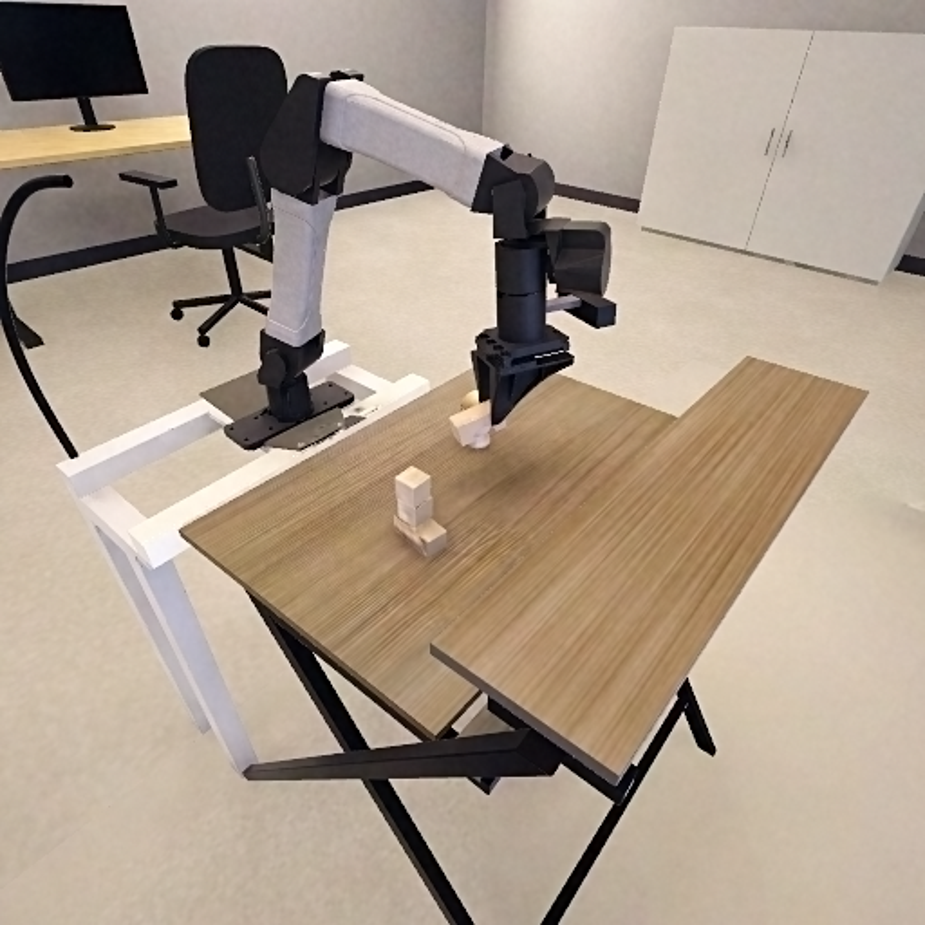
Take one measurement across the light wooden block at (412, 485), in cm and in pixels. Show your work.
Real span ≈ 4.7 cm
Edge pixels: (412, 466), (412, 507)
Span in pixels = 507 − 466 = 41 px
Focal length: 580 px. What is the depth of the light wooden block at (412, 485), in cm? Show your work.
Distance = focal length × real span / span in pixels = 580 × 4.7 / 41 = 66.5 cm
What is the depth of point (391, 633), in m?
0.580
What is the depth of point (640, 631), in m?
0.434
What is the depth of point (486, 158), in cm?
55.6
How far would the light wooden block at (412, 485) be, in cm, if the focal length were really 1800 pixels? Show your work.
Distance = focal length × real span / span in pixels = 1800 × 4.7 / 41 = 206.3 cm
